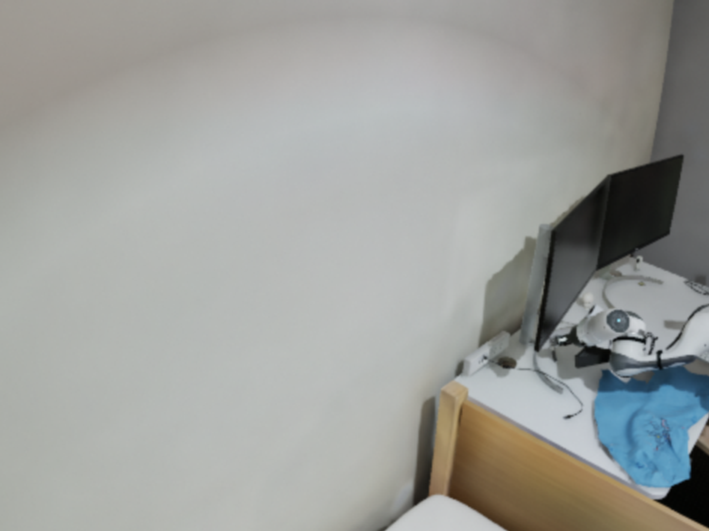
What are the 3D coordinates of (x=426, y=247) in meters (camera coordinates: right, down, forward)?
(0.180, -0.045, 1.454)

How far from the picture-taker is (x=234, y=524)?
4.182ft

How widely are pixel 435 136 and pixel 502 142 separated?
308mm

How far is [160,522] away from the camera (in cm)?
109.9

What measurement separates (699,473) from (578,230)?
1.793 metres

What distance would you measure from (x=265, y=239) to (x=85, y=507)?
0.612m

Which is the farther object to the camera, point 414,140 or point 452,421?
point 452,421

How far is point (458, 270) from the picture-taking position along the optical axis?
160.3 centimetres

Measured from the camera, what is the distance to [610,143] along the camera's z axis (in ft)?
7.026

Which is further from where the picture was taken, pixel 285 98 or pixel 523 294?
pixel 523 294

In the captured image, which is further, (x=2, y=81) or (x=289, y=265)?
(x=289, y=265)

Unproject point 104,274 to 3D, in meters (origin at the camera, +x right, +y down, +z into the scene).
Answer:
(-0.388, 0.011, 0.852)

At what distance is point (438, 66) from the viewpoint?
124.9 centimetres

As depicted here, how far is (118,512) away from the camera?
100.8 centimetres

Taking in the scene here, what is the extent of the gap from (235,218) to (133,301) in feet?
0.750

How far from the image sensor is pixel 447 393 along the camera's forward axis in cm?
158.8

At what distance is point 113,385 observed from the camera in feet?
3.036
